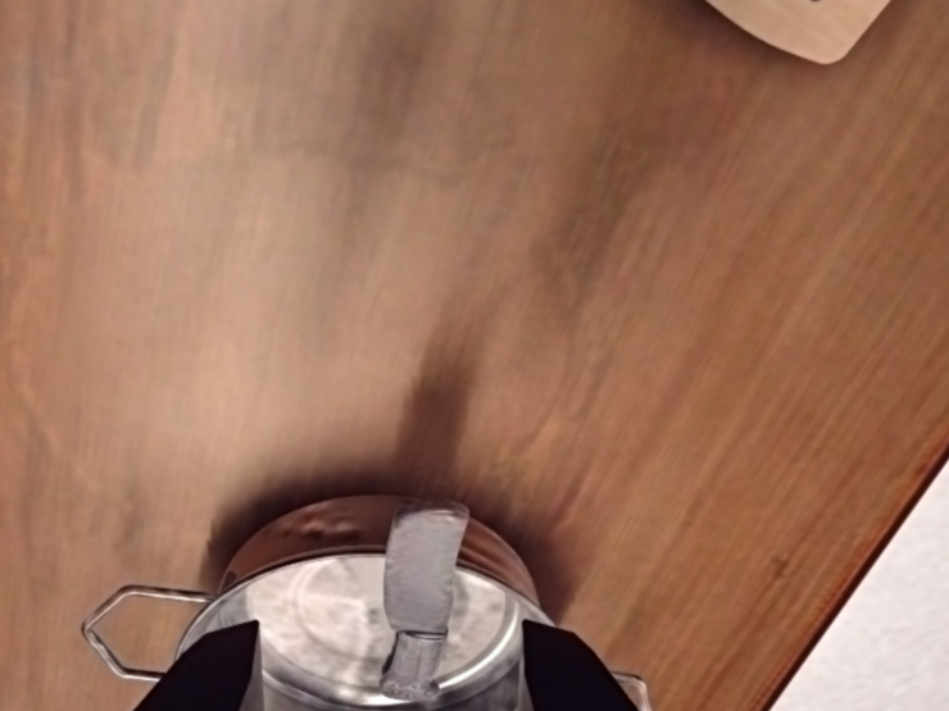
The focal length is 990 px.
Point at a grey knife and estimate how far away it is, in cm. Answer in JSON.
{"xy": [414, 546], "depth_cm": 20.4}
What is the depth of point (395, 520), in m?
0.196
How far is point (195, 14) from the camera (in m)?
0.184
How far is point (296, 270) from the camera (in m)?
0.214
